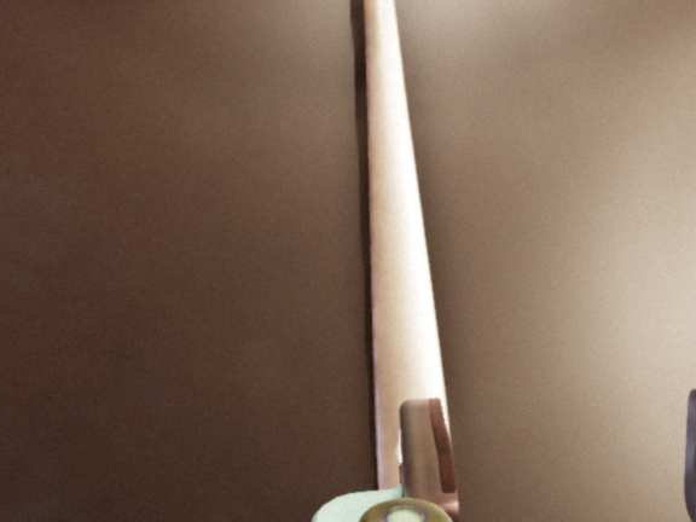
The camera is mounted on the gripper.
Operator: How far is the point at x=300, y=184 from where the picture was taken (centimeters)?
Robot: 28.0 cm
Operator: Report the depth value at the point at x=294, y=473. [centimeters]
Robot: 24.9 cm
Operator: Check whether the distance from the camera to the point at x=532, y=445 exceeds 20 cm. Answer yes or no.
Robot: yes
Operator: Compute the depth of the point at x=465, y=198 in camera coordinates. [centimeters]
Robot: 27.7 cm
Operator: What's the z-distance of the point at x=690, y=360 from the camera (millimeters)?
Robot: 257 mm
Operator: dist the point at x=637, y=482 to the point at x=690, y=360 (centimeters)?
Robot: 3.4 cm
